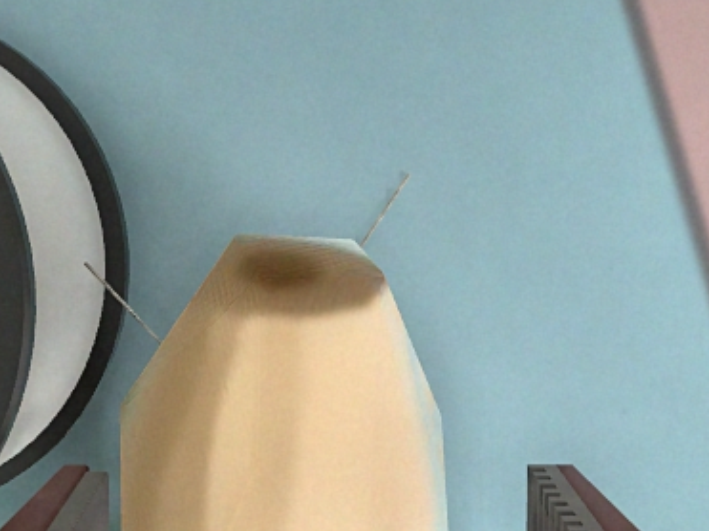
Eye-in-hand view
How far is point x=293, y=415 located from point x=364, y=400? Report lengths in cm.
1.0 centimeters

is point x=537, y=468 further away than 10 centimeters from cam
Yep

Is point x=364, y=400 out past 9.7 centimeters from the camera?
Yep

